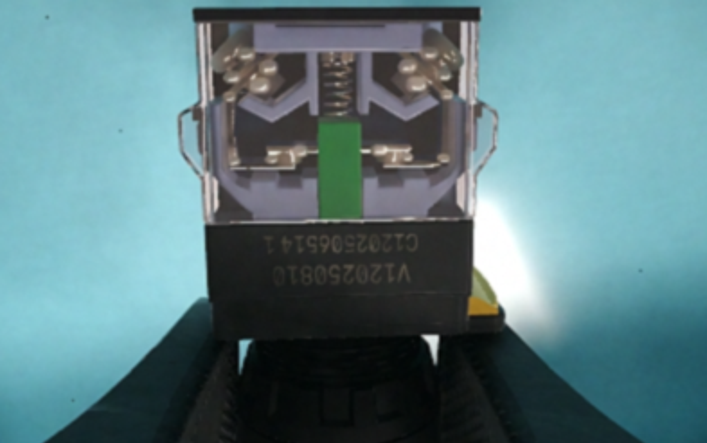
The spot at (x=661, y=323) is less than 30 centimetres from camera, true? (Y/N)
Y
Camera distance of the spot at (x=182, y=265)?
about 18.5 centimetres
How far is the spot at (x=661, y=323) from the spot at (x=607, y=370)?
about 1.7 centimetres
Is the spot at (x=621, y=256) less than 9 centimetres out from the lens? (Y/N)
N
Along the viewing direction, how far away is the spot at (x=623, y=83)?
about 16.5 centimetres
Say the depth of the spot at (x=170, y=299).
about 18.9 centimetres
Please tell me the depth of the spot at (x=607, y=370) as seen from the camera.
about 19.2 centimetres
